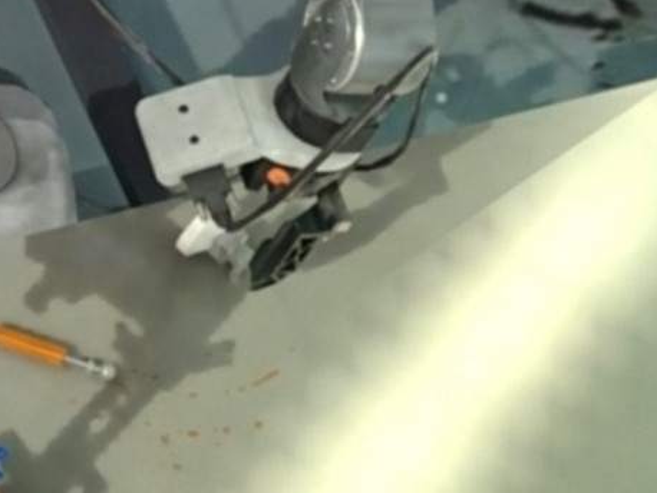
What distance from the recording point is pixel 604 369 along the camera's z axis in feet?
3.542

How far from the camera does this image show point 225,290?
1062 mm

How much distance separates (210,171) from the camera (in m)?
0.894

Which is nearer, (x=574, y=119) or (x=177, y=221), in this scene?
(x=177, y=221)

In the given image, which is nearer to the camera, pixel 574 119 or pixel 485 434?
pixel 485 434

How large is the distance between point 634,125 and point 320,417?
33.2 centimetres

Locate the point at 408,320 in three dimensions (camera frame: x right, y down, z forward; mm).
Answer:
(50, 46, 1073)

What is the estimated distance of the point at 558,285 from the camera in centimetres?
110.8

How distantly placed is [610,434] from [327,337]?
0.601 ft

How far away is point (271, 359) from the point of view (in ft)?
3.414

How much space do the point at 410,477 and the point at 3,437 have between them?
0.779 feet

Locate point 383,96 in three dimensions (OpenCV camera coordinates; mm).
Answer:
(26, -71, 823)

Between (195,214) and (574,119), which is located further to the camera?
(574,119)

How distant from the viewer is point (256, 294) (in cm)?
106.4

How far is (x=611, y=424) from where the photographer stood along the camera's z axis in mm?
1058

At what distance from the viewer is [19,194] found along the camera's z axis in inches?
47.35

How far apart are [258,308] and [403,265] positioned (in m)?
0.101
